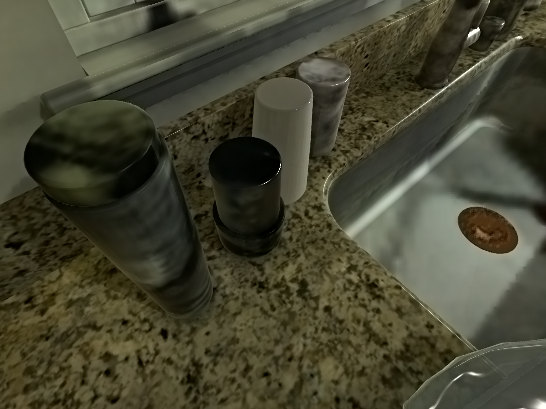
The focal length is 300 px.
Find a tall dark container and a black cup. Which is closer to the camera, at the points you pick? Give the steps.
Tall dark container: at (123, 217), depth ~ 15.4 cm
Black cup: at (238, 215), depth ~ 29.6 cm
Depths: 15.4 < 29.6
Closer: tall dark container
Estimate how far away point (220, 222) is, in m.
0.335
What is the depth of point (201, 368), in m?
0.293
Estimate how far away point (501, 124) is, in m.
0.821
